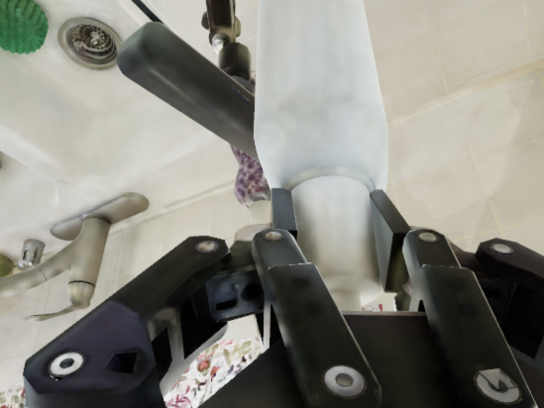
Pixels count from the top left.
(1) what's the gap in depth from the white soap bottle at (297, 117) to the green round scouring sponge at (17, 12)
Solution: 0.555 m
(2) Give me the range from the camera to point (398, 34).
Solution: 0.576 m
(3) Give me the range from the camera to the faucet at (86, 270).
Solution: 0.819 m
